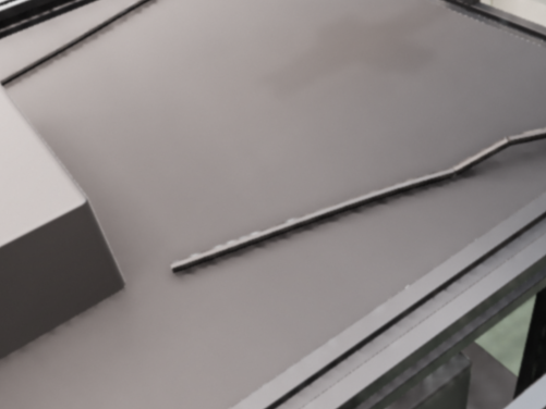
From the viewpoint of this photo, the cable at (x=130, y=9) is 637 millimetres away.
Going straight from point (x=278, y=244) to the cable at (x=130, y=9) covers 365 millimetres.
The depth at point (x=441, y=239) is 367 millimetres.
Point (x=463, y=373) sits 572 millimetres from the camera.
Checking point (x=278, y=244) against point (x=147, y=367), the farther from the camera turns out to be point (x=278, y=244).
The distance from point (x=147, y=367) to point (x=56, y=220) is 88 millimetres.
The estimated depth of point (x=252, y=281) from the camera is 363 millimetres.
